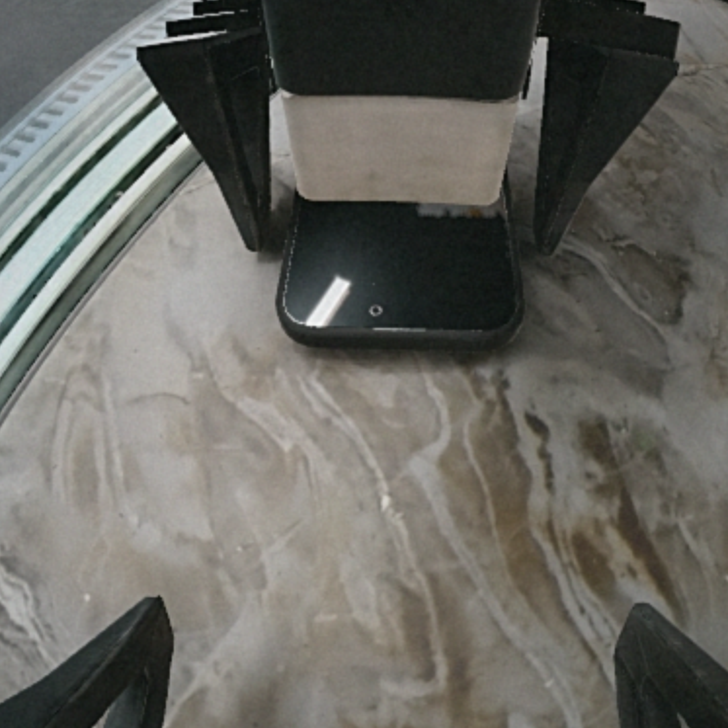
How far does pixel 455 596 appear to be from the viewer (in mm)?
134

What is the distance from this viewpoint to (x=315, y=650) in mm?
129

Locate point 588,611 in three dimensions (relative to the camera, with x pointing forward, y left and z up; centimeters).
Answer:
(12.9, -5.9, -6.6)

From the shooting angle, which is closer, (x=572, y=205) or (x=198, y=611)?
(x=198, y=611)

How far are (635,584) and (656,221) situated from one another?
5.39 inches

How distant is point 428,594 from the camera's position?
135mm

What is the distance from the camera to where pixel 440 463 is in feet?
0.50

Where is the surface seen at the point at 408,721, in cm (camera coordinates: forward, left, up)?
(11.9, -1.0, -8.9)

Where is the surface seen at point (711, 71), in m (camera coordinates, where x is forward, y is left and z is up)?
(0.248, -0.198, 0.174)

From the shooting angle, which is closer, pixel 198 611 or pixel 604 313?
pixel 198 611

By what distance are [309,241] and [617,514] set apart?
0.12 metres

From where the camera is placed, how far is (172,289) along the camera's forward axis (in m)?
0.19

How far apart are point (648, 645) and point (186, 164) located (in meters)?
0.24

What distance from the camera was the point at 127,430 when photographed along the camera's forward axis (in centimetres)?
16.2

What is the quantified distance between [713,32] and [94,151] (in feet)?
1.25

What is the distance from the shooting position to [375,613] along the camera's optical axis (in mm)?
133

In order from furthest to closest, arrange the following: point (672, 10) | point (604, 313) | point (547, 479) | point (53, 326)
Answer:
point (672, 10)
point (53, 326)
point (604, 313)
point (547, 479)

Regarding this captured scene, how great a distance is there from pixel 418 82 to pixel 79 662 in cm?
9.8

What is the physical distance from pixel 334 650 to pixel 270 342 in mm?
94

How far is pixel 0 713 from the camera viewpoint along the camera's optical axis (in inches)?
2.23

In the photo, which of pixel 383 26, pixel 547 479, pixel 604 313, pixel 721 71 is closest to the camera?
pixel 383 26

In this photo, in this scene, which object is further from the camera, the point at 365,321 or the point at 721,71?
the point at 721,71

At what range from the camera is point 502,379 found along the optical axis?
0.16 meters
